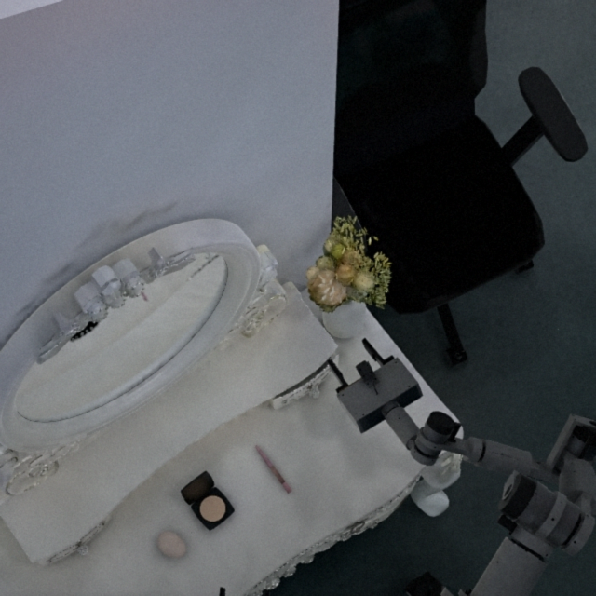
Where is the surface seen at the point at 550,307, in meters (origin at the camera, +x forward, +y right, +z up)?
(3.846, 0.672, -0.026)

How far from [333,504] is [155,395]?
42.5cm

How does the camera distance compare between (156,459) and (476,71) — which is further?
(476,71)

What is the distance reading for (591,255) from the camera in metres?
3.894

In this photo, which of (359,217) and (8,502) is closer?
(8,502)

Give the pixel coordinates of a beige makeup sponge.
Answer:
(175, 542)

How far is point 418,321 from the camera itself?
3.836m

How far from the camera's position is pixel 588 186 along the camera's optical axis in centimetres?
396.0

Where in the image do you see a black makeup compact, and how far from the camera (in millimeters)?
[206,501], 2910 millimeters

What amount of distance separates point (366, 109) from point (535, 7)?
1070 mm

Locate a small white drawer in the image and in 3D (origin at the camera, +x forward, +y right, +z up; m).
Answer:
(304, 386), at (2.925, 0.012, -0.178)

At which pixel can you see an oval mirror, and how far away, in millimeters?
(198, 303), 2640 millimeters

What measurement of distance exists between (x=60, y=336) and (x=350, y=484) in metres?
0.906

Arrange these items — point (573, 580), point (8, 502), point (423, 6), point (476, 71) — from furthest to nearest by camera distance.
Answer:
1. point (573, 580)
2. point (476, 71)
3. point (423, 6)
4. point (8, 502)

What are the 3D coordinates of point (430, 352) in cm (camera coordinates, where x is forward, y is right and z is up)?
(380.8, 34.9, -14.3)

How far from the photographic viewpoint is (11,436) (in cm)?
250.3

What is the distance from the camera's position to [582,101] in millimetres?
4044

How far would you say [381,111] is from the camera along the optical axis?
334.2cm

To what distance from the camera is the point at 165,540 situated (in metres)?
2.864

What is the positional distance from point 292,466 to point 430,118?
974 mm

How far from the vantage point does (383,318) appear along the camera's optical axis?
383.9cm
